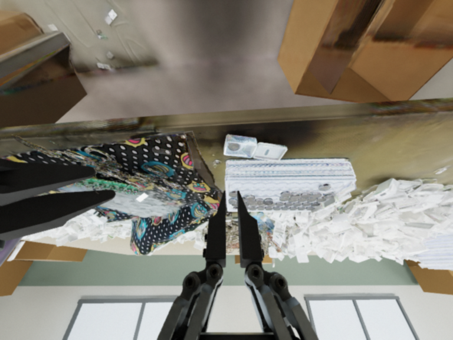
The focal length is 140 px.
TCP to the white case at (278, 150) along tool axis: 2.1 cm.
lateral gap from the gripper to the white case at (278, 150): Right: 4.3 cm.
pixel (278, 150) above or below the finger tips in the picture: Above.
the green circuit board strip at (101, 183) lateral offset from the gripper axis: Left: 16.0 cm.
